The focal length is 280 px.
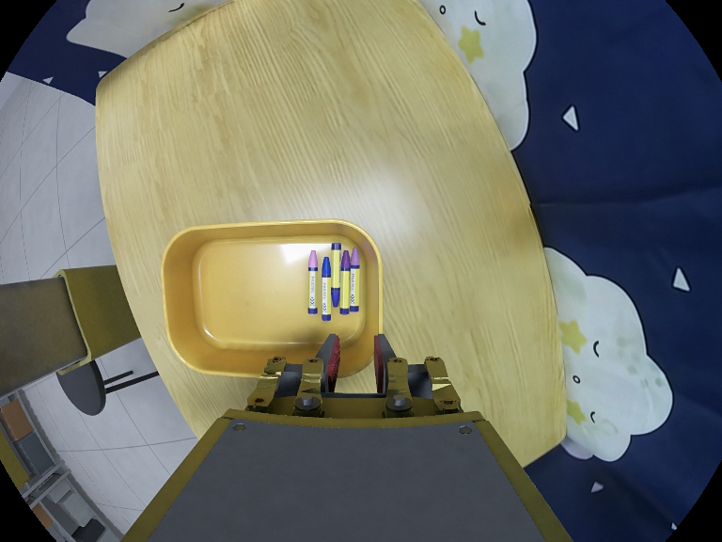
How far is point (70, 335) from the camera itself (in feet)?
0.75

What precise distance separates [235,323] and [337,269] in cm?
14.8

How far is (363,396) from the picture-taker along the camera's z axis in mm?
115

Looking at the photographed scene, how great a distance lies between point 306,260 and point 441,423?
27.1 centimetres

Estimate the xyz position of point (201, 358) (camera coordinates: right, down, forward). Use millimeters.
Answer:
(-188, 104, 284)

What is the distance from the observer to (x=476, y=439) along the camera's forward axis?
2.68 inches

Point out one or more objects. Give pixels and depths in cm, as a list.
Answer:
- stool (85, 385): 57.7 cm
- yellow plastic tray (247, 314): 32.6 cm

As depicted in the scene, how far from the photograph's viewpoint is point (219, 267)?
0.32 meters

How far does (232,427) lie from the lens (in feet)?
0.24

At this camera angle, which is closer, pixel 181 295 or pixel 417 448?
pixel 417 448

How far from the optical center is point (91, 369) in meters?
0.58

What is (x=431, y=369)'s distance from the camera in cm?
13.2

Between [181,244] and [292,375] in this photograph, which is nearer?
[292,375]

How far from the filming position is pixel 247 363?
29.0 centimetres

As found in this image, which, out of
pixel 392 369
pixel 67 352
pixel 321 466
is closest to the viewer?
pixel 321 466

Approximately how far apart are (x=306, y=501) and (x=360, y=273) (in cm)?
28.8

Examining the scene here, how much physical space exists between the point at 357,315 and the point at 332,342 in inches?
5.89

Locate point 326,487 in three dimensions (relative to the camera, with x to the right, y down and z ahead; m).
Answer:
(-0.008, 0.051, 0.052)
